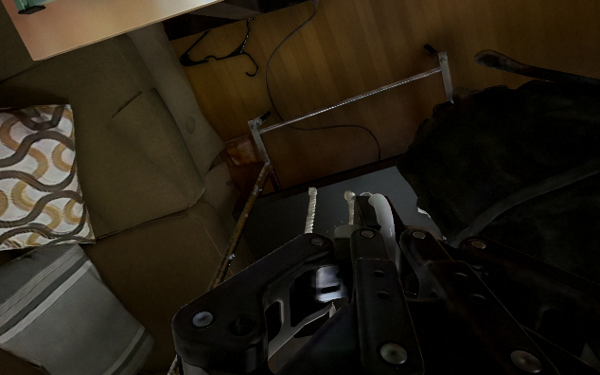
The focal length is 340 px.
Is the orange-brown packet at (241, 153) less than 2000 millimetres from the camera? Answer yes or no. Yes
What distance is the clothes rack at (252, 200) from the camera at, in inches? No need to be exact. 41 inches
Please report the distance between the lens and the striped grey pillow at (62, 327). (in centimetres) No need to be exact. 112 centimetres
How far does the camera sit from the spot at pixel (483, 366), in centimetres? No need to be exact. 7 centimetres
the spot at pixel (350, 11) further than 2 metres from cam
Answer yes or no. No
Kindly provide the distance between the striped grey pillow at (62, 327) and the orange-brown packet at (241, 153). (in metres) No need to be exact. 0.86 metres
